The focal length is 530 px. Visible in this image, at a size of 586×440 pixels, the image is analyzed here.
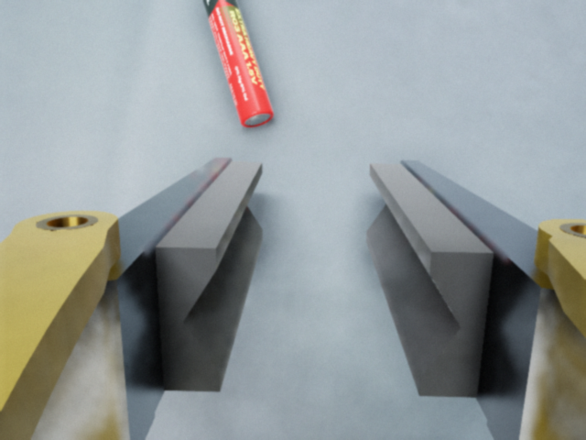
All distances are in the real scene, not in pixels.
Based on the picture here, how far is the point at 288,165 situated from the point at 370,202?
2.7cm

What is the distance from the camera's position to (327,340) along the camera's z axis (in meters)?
0.15

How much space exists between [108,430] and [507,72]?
0.506ft

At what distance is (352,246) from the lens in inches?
6.14

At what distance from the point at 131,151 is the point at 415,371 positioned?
0.12 m

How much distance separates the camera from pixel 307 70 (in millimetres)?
166

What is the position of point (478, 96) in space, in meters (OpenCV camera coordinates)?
(0.057, -0.038, 0.163)

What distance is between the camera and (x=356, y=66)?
0.544ft

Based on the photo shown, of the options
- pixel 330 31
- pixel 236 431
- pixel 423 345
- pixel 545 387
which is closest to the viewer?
pixel 545 387

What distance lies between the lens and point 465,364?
0.07 metres

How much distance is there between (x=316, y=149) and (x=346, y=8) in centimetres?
4.8

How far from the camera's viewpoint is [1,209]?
16.1 centimetres

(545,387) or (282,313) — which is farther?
(282,313)

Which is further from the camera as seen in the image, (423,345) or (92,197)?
(92,197)

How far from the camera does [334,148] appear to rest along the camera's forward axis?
161mm

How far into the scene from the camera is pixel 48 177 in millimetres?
162

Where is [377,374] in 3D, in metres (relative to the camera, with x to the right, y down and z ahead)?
(0.024, 0.044, 0.149)

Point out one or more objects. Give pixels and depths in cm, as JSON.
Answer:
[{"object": "red battery", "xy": [230, 25], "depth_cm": 15.8}]
